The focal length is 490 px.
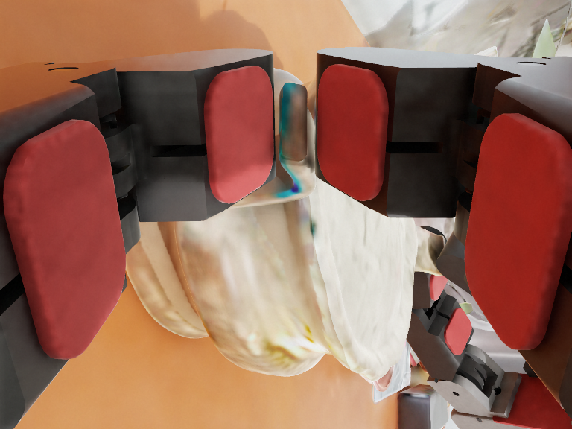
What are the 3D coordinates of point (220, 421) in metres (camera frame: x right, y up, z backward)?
(-0.040, -0.128, -0.303)

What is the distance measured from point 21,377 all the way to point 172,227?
0.532 ft

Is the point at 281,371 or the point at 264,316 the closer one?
the point at 264,316

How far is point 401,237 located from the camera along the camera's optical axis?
11.62 inches

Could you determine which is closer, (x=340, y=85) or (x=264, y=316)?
(x=340, y=85)

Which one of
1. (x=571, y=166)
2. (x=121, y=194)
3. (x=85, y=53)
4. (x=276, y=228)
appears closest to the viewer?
(x=571, y=166)

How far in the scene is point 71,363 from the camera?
210 millimetres

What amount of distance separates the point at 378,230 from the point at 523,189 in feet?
0.534

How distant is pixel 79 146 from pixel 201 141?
0.046 m

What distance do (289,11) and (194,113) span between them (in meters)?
0.363

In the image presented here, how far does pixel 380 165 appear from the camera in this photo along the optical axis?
0.122 m

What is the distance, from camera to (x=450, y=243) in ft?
1.056

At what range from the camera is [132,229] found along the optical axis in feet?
0.382

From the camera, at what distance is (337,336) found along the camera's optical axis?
0.623ft

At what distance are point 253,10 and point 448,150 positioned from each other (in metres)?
0.304

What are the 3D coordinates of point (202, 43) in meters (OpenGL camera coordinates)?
(-0.054, 0.110, -0.315)

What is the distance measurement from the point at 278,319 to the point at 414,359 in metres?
0.592

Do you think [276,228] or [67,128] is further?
[276,228]

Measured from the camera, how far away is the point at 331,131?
138 mm

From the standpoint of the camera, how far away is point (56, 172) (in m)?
0.068

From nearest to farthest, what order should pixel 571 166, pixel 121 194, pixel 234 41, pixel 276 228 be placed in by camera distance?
pixel 571 166
pixel 121 194
pixel 276 228
pixel 234 41

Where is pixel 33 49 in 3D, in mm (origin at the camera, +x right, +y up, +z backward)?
(-106, 69, -205)

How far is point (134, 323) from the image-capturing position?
0.244 m
